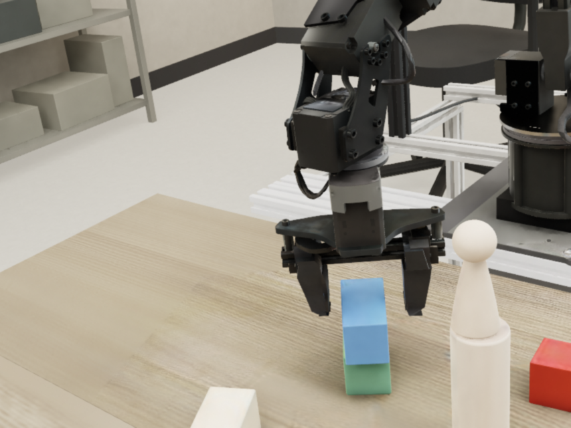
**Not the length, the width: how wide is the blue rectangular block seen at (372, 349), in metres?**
Approximately 0.027 m.

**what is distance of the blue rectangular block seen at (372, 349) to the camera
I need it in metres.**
Approximately 0.481 m.

